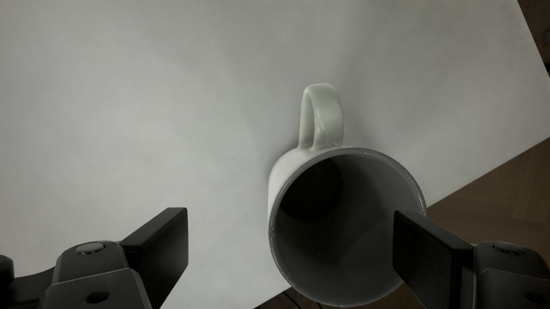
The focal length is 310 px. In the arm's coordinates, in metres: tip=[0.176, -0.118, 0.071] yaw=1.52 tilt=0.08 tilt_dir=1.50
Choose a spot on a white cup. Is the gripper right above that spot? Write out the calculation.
White cup: pixel (312, 201)
Where the gripper would land: (278, 204)
Gap right in the image ~ 0.041 m
Gap up in the image ~ -0.028 m
Image right, in the arm's axes = (cos(yaw), sin(yaw)) = (cos(1.52), sin(1.52)) = (0.051, 0.999)
Image up, in the arm's axes = (-sin(yaw), cos(yaw)) = (-0.999, 0.051)
Move = gap right * image right + gap up * image up = 0.041 * (0.051, 0.999) + (-0.028) * (-0.999, 0.051) = (0.030, 0.040) m
New position = tip + move = (0.176, -0.118) + (0.030, 0.040) = (0.206, -0.078) m
Length of the move = sqrt(0.030**2 + 0.040**2) = 0.050 m
Lined up (within 0.02 m)? 0.050 >= 0.02, so no
